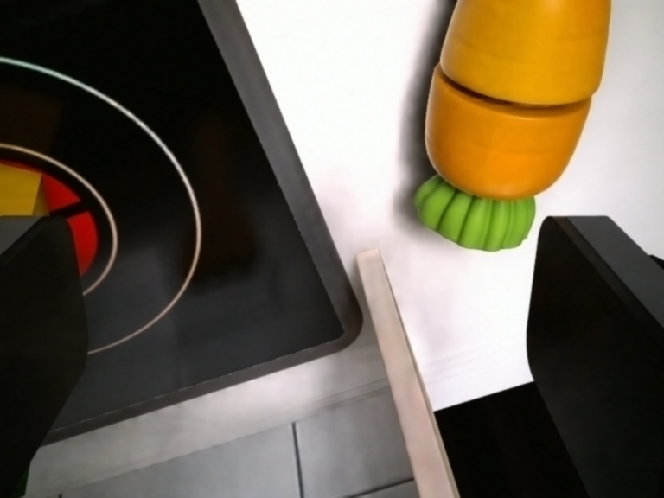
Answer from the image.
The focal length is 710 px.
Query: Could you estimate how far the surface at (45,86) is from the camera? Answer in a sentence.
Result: I'd say 16.8 cm.
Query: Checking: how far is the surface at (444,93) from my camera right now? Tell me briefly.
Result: About 16.3 cm.
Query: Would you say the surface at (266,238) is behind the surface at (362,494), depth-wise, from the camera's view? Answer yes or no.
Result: no
